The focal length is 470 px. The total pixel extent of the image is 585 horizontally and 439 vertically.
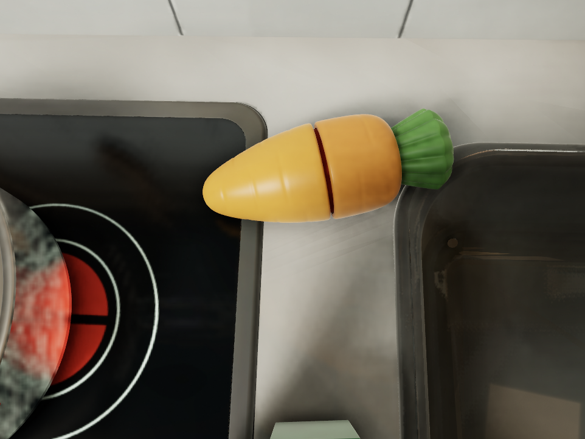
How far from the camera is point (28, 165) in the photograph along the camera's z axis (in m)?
0.197

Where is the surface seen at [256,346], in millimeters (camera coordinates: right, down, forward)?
(-14, 48, 179)

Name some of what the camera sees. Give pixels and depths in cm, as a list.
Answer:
- carrot [246, 183]: 16.5 cm

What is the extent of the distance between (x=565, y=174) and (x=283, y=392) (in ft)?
0.478

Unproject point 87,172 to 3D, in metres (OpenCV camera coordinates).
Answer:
(-0.086, -0.020, 0.196)

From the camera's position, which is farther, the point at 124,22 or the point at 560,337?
the point at 560,337

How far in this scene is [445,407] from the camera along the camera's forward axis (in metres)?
0.225

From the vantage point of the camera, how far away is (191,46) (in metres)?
0.215

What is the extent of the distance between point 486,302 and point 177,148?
0.551 feet

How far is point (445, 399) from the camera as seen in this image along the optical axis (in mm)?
226

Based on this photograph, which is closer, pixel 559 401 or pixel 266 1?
pixel 266 1

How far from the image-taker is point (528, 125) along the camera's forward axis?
7.94 inches

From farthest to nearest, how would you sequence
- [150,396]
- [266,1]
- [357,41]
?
1. [357,41]
2. [266,1]
3. [150,396]

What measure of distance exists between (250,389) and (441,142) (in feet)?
0.366

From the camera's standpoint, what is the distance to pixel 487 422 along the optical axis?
0.224 metres

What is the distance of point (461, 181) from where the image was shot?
0.198 m

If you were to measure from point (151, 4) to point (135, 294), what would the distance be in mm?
120

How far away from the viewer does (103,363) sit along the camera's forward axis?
0.176 m
